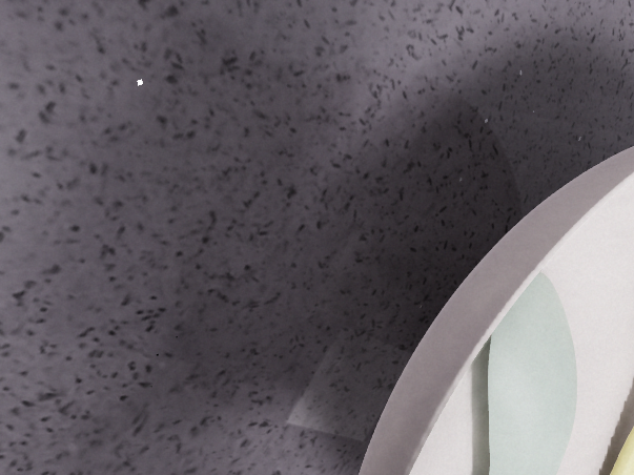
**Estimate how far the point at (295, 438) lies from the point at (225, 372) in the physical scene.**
1.8 inches.

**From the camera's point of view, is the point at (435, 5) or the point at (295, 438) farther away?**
The point at (295, 438).

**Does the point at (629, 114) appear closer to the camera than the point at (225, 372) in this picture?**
Nope.

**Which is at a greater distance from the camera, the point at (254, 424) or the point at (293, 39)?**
The point at (254, 424).

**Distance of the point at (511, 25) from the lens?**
7.3 inches.

